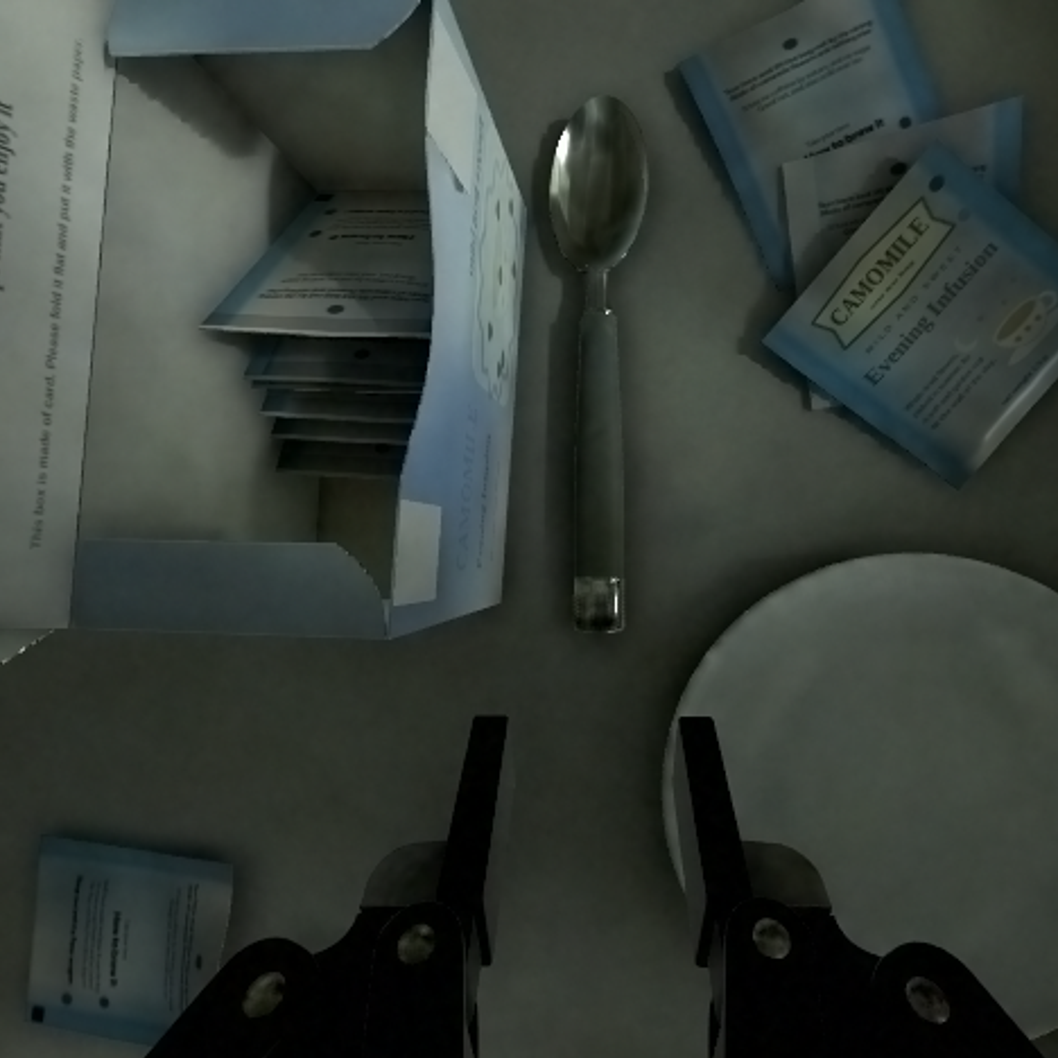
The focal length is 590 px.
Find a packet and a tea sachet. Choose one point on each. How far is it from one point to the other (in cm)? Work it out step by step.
Packet: at (89, 957), depth ≈ 20.2 cm
Tea sachet: at (889, 308), depth ≈ 17.4 cm
Offset across the image ≈ 33.5 cm
Depth offset = 20.2 - 17.4 = 2.8 cm
Total distance = √(offset across the image² + depth offset²) = √(33.5² + 2.8²) = 33.6 cm
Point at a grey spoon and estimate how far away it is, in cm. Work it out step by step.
Pixel: (602, 200)
Edges: (599, 94), (599, 632)
Span in pixels = 632 - 94 = 538 px
True span ≈ 16.6 cm
Depth = focal length × true span / span in pixels = 590 × 16.6 / 538 = 18.2 cm
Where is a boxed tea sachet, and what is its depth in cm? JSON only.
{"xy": [347, 258], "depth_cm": 15.5}
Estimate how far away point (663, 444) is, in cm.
18.9
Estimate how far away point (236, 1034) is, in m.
0.071
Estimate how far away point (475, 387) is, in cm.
15.2
